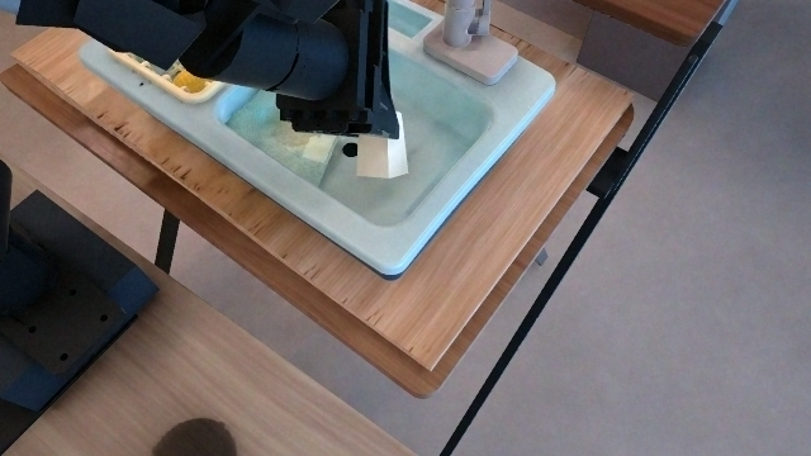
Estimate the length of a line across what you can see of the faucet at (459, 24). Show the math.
True size ≈ 4.2 cm
Edges: (443, 24), (488, 24)
Size in pixels = 488 − 443 = 45 px
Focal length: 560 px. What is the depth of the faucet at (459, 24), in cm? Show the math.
Distance = focal length × true size ÷ size in pixels = 560 × 4.2 ÷ 45 = 52.3 cm
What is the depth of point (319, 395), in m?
0.491
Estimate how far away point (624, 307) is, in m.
1.249
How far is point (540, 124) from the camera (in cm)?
60.9
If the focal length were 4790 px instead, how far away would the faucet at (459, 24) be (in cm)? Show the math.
Distance = focal length × true size ÷ size in pixels = 4790 × 4.2 ÷ 45 = 447.1 cm
